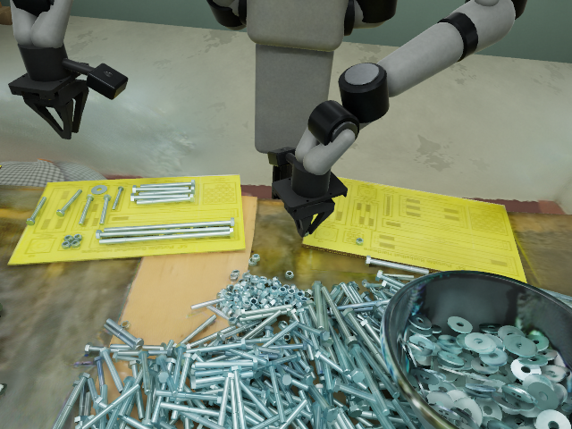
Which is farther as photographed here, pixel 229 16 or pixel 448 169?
pixel 448 169

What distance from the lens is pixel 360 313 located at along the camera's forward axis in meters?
0.64

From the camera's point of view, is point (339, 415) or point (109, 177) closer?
point (339, 415)

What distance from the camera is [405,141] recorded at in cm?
247.2

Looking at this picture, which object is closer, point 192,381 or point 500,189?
point 192,381

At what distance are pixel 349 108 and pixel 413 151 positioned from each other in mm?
1946

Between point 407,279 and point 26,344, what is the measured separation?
1.885 ft

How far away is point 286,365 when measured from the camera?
552 mm

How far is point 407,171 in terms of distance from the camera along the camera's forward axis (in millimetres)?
2239

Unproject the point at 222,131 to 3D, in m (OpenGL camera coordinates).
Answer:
(-0.371, 0.479, -2.438)

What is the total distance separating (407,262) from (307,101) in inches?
17.36

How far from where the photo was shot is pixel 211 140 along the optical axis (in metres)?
2.36

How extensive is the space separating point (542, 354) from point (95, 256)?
2.160 ft

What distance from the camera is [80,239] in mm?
719

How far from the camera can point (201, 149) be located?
2.28 m

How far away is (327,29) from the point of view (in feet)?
2.68

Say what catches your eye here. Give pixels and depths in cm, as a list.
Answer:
- long bolt [202,230]: 74.1 cm
- yellow card [39,244]: 71.1 cm
- washer [523,349]: 48.6 cm
- silver bolt [334,310]: 61.1 cm

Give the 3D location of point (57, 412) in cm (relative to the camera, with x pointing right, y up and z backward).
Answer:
(-27.8, -24.1, -51.2)
